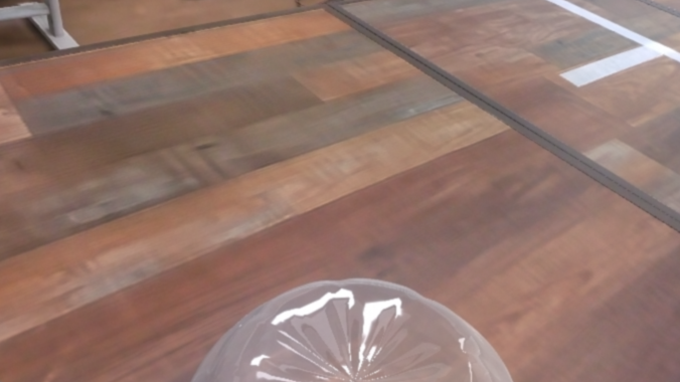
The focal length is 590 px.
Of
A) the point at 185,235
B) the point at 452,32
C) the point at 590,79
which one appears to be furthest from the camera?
the point at 452,32

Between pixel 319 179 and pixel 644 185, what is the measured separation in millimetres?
256

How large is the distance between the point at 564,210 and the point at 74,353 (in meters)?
0.321

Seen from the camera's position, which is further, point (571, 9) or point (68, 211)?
point (571, 9)

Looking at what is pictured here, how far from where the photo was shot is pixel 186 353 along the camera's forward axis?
28.9 cm

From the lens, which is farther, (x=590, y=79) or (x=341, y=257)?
(x=590, y=79)

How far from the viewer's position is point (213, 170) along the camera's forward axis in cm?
40.2

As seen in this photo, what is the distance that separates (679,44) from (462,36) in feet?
0.944

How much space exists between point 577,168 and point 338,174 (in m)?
0.194

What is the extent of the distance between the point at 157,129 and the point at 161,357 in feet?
0.650

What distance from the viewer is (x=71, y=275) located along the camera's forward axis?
318 millimetres

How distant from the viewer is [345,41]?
589mm

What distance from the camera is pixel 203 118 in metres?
0.450

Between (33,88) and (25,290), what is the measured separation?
0.207m

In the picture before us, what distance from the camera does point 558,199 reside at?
42.4 cm

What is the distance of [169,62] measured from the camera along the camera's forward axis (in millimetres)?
511

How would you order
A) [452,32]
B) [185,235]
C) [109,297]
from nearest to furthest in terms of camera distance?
[109,297] < [185,235] < [452,32]

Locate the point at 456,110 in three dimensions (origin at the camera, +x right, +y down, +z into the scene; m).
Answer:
(0.101, -0.071, 0.508)

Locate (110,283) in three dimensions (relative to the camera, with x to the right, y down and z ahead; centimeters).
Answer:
(-12.2, 4.9, 31.6)

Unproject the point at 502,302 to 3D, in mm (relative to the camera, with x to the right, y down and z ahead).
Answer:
(94, 65, 339)

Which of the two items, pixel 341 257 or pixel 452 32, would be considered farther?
pixel 452 32

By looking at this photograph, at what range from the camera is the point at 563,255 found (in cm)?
37.7

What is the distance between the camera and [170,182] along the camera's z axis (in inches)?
15.24
